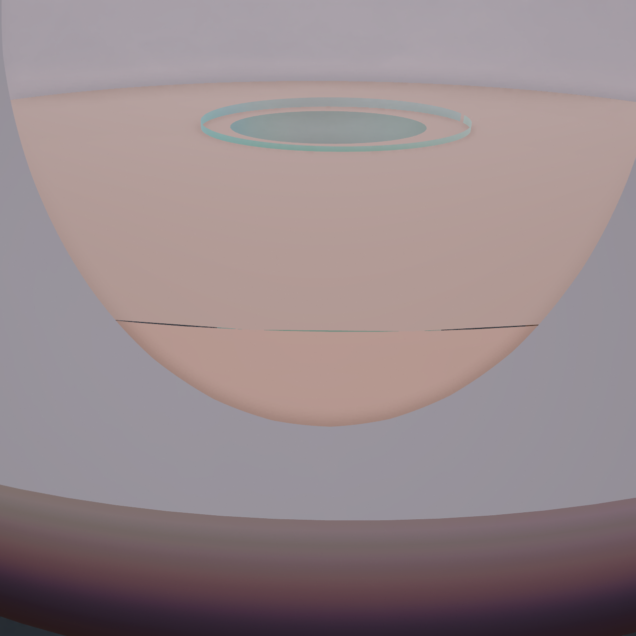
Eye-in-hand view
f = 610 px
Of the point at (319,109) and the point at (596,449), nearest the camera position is the point at (596,449).
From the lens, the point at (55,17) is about 0.08 m away.
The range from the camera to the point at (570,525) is 0.02 m.
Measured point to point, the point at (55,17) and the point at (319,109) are 0.04 m apart.
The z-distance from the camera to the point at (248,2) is 0.09 m.
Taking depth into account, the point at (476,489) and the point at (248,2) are 0.09 m apart.
